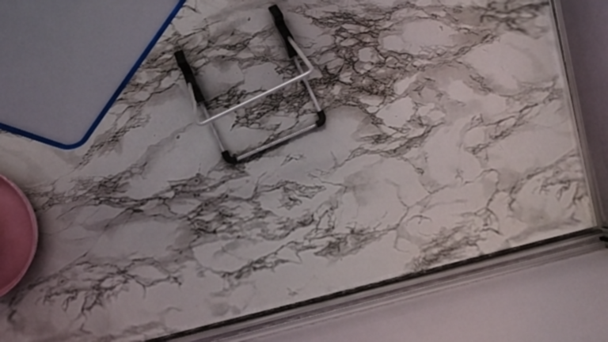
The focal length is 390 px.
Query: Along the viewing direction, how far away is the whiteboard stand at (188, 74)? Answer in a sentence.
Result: The whiteboard stand at (188, 74) sits about 21.2 in away.
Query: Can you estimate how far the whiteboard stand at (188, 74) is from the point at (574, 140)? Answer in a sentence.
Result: It comes to 23.2 in.
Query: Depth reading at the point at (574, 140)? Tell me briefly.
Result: Around 23.7 in.
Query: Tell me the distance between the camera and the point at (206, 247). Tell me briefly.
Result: Maybe 22.6 in.
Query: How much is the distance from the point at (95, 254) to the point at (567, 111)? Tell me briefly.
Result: Estimated: 29.2 in.
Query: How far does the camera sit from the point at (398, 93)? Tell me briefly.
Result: Somewhere near 22.9 in.
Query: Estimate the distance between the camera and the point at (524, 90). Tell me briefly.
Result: Close to 23.4 in.
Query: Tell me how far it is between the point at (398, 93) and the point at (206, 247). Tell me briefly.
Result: About 14.4 in.
